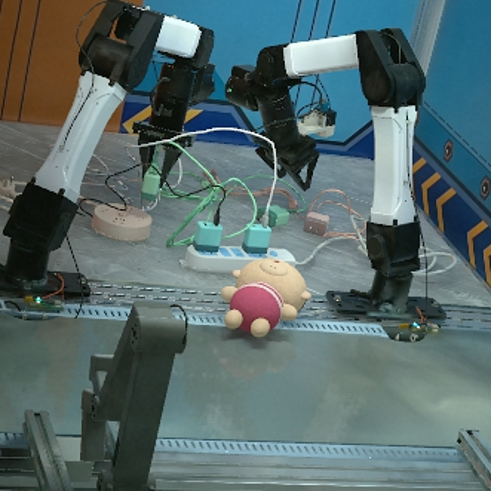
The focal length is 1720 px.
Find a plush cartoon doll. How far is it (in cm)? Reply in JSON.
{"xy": [282, 290], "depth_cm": 270.8}
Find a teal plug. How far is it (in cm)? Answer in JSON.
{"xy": [261, 238], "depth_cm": 289.8}
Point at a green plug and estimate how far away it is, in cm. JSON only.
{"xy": [150, 195], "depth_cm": 290.7}
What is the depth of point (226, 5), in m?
3.429
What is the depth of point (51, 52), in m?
3.355
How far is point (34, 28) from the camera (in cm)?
332.5
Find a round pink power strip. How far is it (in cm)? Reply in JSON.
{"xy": [122, 227], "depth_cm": 289.2}
